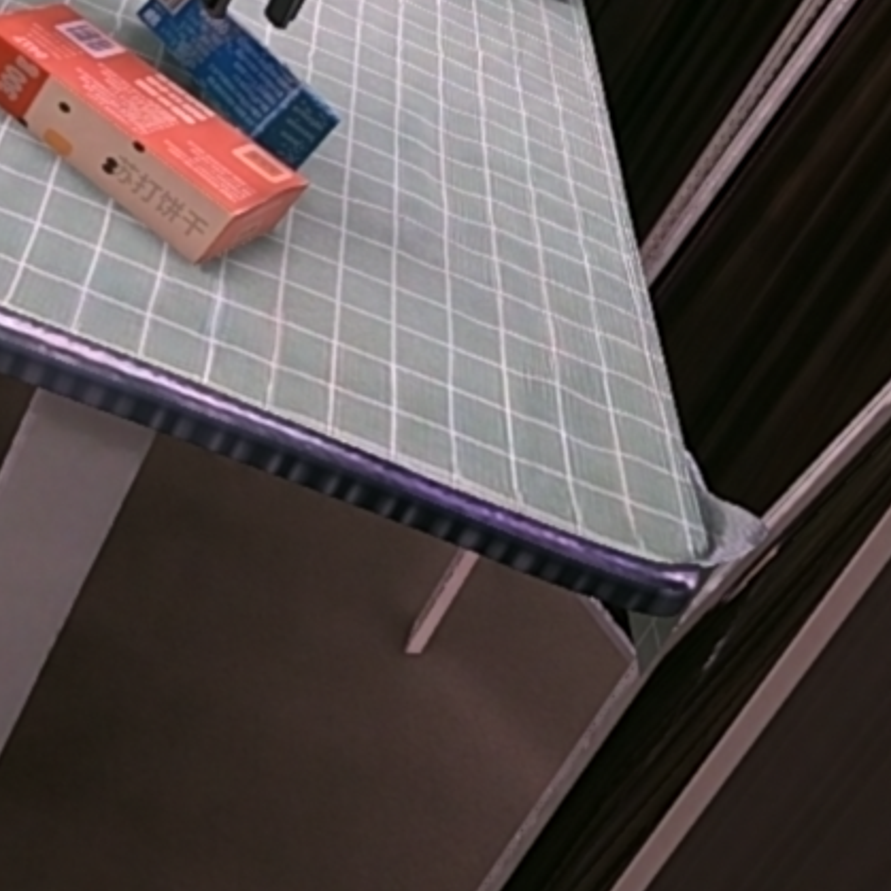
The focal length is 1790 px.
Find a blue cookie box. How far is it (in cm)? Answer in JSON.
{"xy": [186, 30], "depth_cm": 124.9}
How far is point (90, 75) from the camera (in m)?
1.13
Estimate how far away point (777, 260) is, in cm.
172.9
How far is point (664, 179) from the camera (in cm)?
233.8
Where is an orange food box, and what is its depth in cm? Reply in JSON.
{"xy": [35, 47], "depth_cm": 113.0}
